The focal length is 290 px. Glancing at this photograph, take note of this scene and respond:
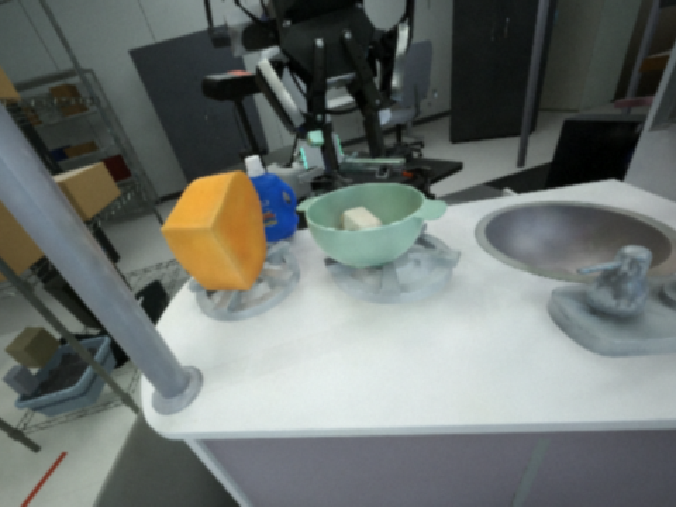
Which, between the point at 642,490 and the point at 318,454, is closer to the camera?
the point at 318,454

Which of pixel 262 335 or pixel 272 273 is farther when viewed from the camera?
pixel 272 273

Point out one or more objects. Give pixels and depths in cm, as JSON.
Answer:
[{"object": "light green pan", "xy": [393, 233], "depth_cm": 25.4}, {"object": "orange wedge", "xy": [227, 255], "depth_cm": 25.3}, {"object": "tap knob", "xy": [628, 265], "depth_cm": 21.0}]

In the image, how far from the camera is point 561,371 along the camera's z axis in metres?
0.216

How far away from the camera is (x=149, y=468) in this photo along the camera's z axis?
1.021 ft

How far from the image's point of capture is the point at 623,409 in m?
0.193

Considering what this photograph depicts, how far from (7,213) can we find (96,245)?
118.4 centimetres

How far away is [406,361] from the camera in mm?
233

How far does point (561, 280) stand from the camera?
287 mm

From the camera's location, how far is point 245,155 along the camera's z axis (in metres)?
0.684

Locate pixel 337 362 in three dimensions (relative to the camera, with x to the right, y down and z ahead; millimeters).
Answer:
(-5, 89, 237)

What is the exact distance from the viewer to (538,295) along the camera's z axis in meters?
0.275

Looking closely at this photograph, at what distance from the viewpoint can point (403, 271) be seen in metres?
0.308

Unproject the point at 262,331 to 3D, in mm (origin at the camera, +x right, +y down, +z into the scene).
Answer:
(-80, 77, 275)

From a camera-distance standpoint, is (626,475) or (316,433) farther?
(626,475)

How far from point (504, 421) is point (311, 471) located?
0.157 meters

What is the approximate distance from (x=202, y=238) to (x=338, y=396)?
0.564 feet

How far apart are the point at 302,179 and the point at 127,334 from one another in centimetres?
66.5
